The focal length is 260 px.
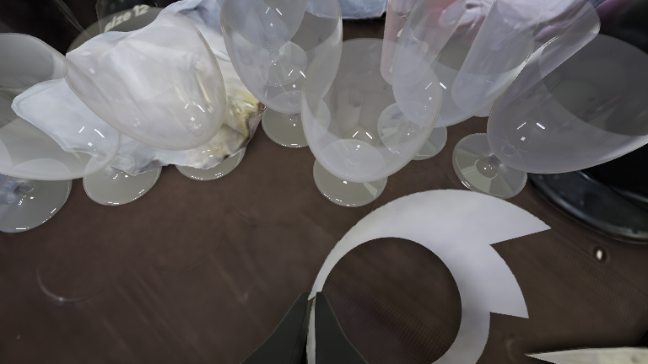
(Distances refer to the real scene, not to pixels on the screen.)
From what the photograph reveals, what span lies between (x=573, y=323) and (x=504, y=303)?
0.394 ft

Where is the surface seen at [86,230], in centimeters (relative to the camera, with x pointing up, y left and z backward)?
(-3.9, 19.3, -21.1)

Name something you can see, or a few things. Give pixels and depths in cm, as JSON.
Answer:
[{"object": "clear goblet", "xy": [395, 90], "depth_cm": 17.6}, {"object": "curled white sheet", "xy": [464, 235], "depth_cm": 13.4}]

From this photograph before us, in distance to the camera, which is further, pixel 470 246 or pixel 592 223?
pixel 592 223

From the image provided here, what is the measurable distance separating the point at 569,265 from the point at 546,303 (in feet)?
0.126

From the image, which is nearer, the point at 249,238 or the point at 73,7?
the point at 249,238

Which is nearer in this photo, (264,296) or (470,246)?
(470,246)

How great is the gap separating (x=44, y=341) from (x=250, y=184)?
17.6 centimetres

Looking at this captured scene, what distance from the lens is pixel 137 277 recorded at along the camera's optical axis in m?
0.198

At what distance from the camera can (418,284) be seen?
19.9cm

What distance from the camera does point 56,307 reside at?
0.622 ft

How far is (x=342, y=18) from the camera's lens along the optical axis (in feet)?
0.988

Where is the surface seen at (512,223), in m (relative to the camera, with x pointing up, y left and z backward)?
(-0.016, -0.074, -0.101)

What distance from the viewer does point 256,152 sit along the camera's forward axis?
23.9 centimetres

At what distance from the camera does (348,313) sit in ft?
0.625

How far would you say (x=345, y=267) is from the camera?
203 millimetres

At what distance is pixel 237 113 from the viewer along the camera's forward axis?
0.204 metres

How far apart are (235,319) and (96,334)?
0.097 m
